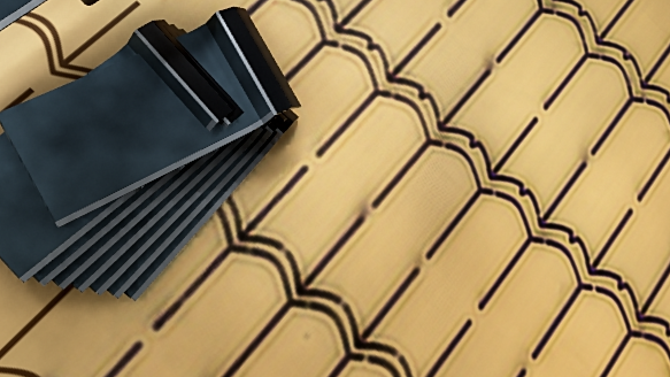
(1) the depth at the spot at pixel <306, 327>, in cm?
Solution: 12.5
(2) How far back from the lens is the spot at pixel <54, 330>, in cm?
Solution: 11.1
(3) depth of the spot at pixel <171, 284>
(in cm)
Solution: 11.9
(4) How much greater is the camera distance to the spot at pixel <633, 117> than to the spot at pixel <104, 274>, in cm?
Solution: 4.8
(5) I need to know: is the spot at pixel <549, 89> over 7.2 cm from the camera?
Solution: yes
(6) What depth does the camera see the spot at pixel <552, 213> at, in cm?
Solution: 14.7
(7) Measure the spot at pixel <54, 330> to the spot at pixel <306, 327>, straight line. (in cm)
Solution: 5.0
